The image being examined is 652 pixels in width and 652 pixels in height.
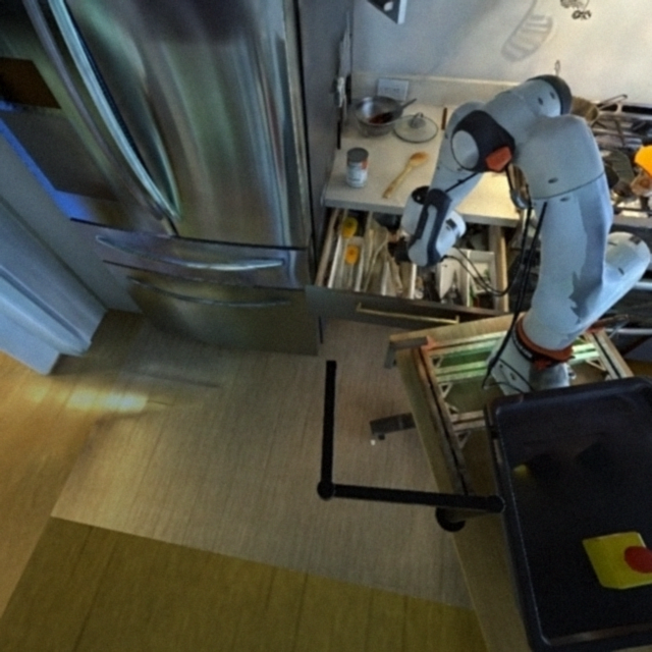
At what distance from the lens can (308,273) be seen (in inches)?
55.77

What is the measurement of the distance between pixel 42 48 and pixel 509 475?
1.361 meters

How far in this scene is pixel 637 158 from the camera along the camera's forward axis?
1205mm

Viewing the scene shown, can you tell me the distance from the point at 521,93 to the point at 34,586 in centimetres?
230.9

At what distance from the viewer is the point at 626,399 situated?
31.73 inches

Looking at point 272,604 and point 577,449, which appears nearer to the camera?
point 577,449

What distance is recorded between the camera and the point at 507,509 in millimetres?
684

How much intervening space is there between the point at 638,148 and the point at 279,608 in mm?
2302

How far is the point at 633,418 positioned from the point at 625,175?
1.055 meters

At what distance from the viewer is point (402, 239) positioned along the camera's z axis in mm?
1164

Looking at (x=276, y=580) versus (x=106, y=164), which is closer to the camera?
(x=106, y=164)

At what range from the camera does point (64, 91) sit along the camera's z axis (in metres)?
0.950

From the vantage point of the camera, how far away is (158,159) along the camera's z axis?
1072 mm

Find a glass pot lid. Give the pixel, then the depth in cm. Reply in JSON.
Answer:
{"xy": [406, 124], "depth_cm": 153.2}

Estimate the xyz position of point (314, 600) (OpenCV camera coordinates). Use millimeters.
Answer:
(-47, 1093, 1528)

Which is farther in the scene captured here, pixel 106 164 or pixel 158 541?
pixel 158 541

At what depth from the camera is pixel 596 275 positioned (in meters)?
0.644

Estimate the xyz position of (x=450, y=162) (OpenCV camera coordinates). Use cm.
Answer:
(26.4, -34.6, 81.1)
